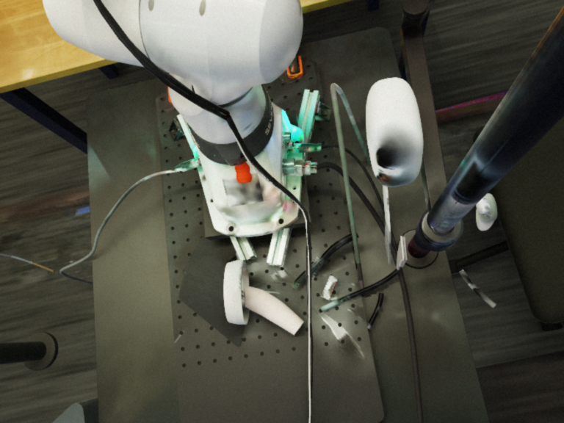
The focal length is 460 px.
The distance from the camera to the spot at (452,363) is 0.68 meters.
A straight line from the white disc at (235,270) to the spot at (452,363) would be 0.35 meters long.
In camera coordinates, the white disc at (235,270) has a depth of 0.67 meters.
The camera is separated from the spot at (209,60) by 0.40 meters.
The straight-line distance between the spot at (209,60) and the spot at (318,26) is 1.42 meters.
The spot at (443,56) lies at roughly 1.59 meters from the camera.
The image puts the spot at (318,26) at a depth of 1.70 meters.
The image puts the spot at (43,208) at a depth of 1.68 meters.
